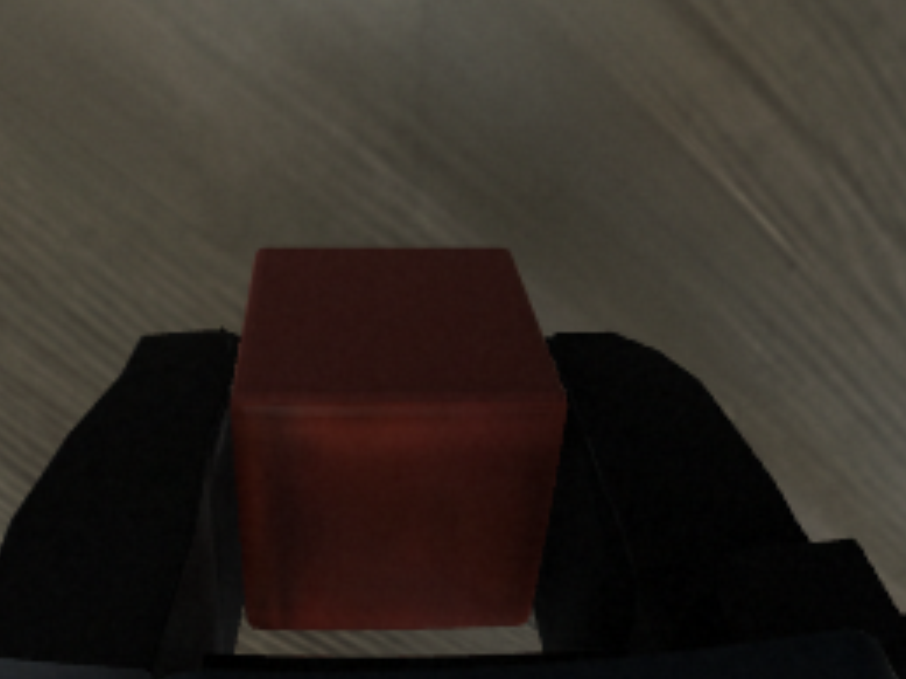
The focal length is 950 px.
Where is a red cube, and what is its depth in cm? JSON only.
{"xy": [386, 491], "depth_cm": 8.2}
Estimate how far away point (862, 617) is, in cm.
5.4
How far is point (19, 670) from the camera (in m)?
0.049
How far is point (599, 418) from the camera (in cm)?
7.9
